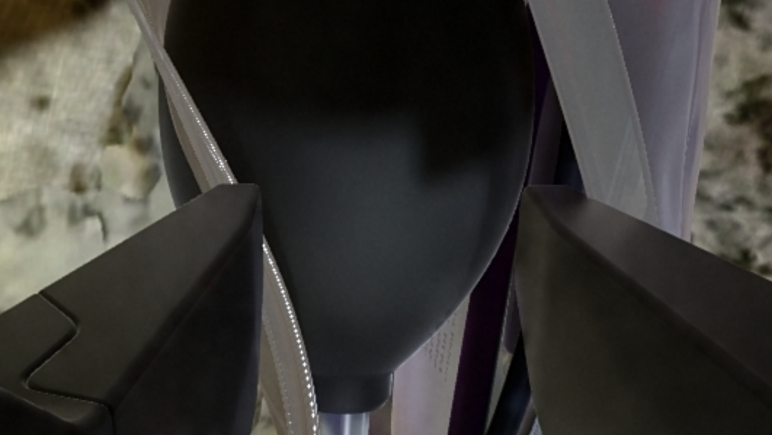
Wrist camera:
how far from the surface at <349, 349> are the gripper tips right now
Round it. Write numbers in words.
=> two inches
Does the end effector have to travel left to line up with the surface at <278, 15>?
=> yep
From fingertips to the surface at <34, 266>, what's the distance? Round it. Write numbers in words.
=> three inches
